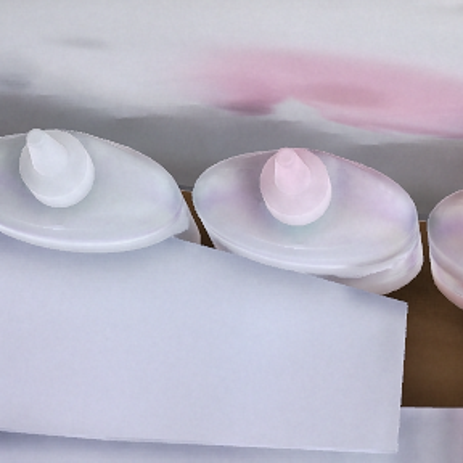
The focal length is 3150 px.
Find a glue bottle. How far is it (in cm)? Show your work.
Location: (352, 208)
Edge pixels: (196, 181), (420, 241)
Apparent span = √((420 - 196)² + (241 - 181)²) = 232 px
True span ≈ 5.3 cm
Distance = focal length · true span / apparent span = 3150 · 5.3 / 232 = 72.0 cm
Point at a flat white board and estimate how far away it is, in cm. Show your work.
Location: (237, 383)
Edge pixels: (195, 443), (204, 246)
Apparent span = √((204 - 195)² + (443 - 246)²) = 197 px
True span ≈ 4.6 cm
Distance = focal length · true span / apparent span = 3150 · 4.6 / 197 = 73.6 cm
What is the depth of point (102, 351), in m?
0.712
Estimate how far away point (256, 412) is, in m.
0.709
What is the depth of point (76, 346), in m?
0.712
